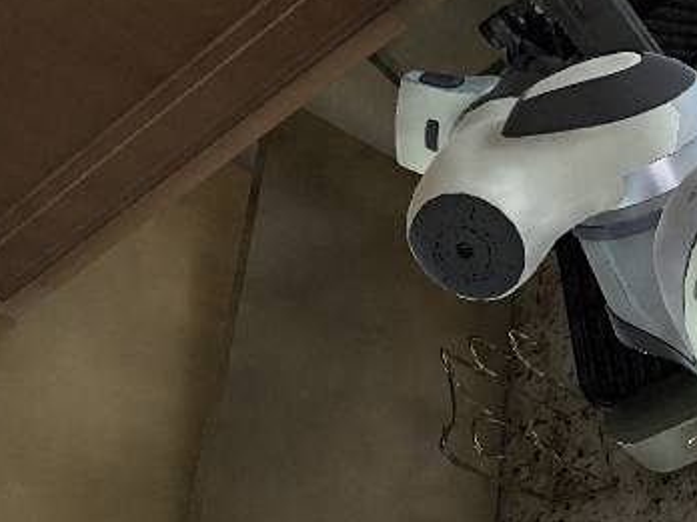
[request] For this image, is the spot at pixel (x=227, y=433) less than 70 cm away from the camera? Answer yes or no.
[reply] no
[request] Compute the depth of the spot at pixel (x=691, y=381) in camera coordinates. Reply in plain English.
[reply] Somewhere near 102 cm.
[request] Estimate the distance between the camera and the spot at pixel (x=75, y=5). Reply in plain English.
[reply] It's roughly 76 cm from the lens.
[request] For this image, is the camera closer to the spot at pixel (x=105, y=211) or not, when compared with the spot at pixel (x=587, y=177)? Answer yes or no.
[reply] no
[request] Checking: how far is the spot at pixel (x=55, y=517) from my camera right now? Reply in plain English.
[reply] Roughly 97 cm.
